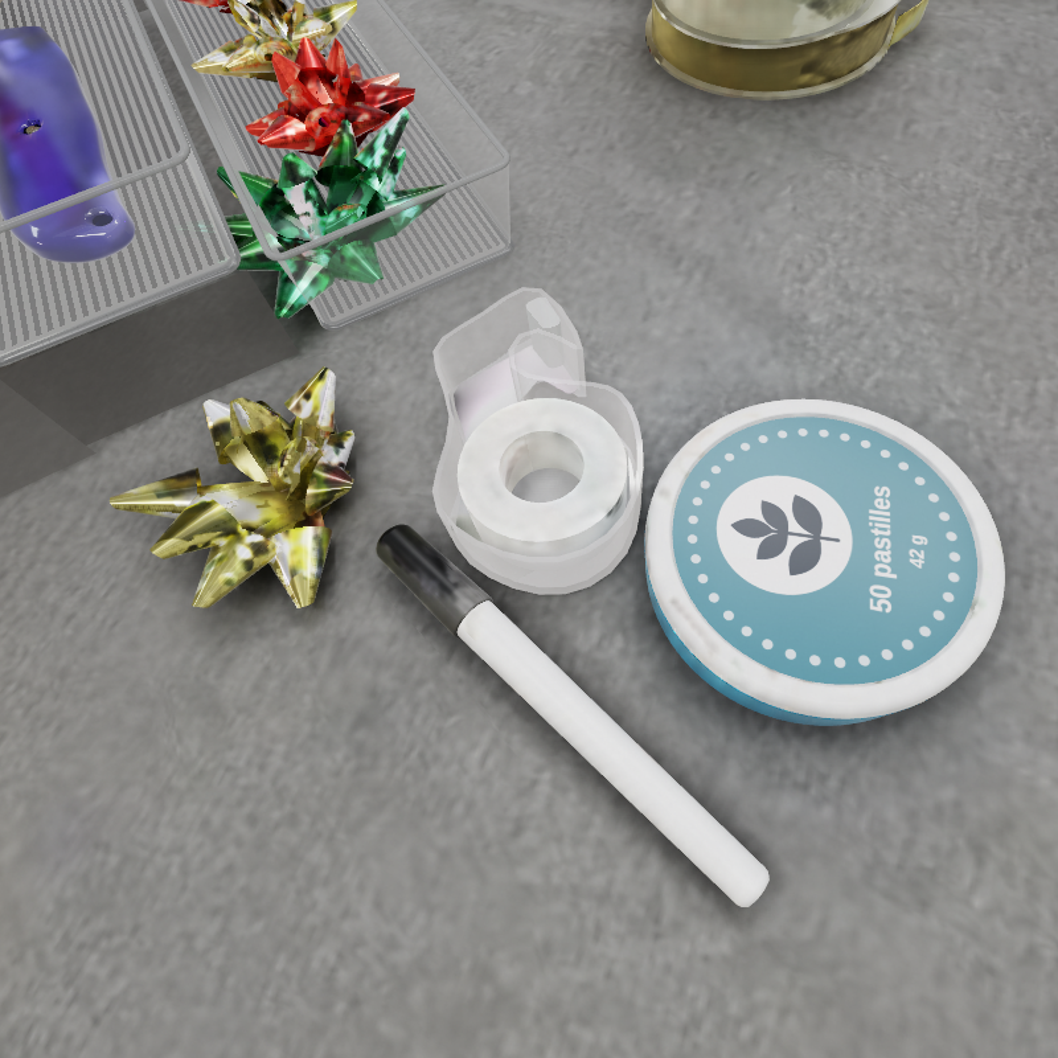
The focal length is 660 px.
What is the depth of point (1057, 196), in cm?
21.8
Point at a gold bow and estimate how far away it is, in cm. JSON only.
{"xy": [298, 504], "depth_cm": 18.4}
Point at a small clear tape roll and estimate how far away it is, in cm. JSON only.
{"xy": [528, 437], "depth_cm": 16.9}
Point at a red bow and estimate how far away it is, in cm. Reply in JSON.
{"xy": [363, 113], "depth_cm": 23.2}
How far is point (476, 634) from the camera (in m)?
0.155
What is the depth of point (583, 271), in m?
0.219
